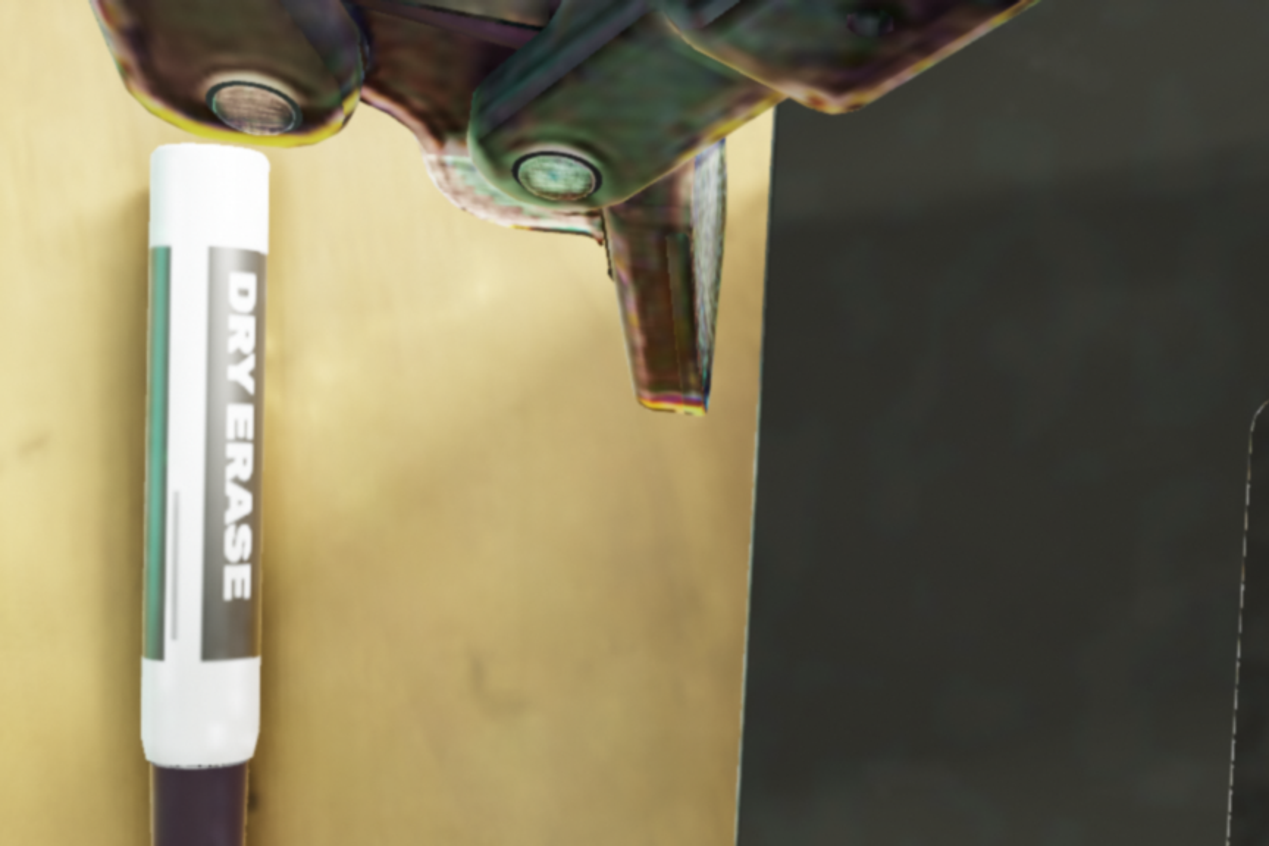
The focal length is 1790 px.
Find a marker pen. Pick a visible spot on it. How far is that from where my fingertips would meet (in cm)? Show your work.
Where the fingertips would meet: pixel (1164, 404), depth ~ 16.9 cm
Marker pen: pixel (179, 713), depth ~ 26.4 cm
Forward = object depth - fingertip depth = 26.4 - 16.9 = 9.5 cm
Right of the fingertips ~ -12.3 cm
Down from the fingertips ~ 4.2 cm
Distance = sqrt(forward**2 + right**2 + down**2) = sqrt(9.5**2 + (-12.3)**2 + 4.2**2) = 16.1 cm
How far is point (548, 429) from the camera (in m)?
0.277
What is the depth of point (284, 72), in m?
0.105
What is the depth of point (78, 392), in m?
0.283
